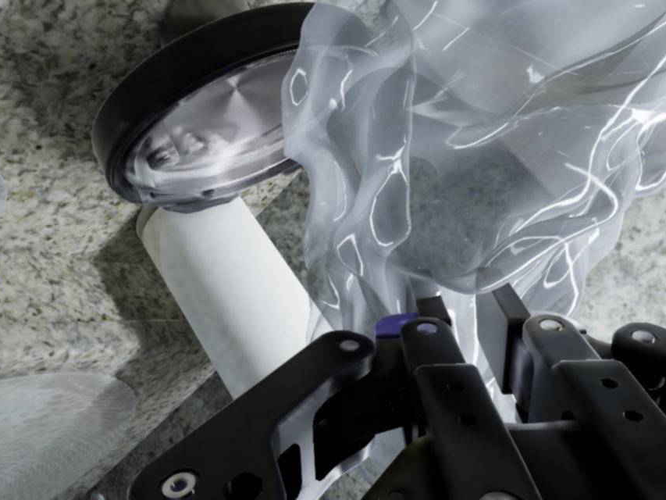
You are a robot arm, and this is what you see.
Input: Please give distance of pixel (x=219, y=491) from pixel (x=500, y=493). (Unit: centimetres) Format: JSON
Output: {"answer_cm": 4.0}
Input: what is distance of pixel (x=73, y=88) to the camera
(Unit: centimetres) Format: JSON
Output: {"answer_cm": 42.0}
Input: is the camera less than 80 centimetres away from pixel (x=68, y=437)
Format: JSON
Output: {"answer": true}
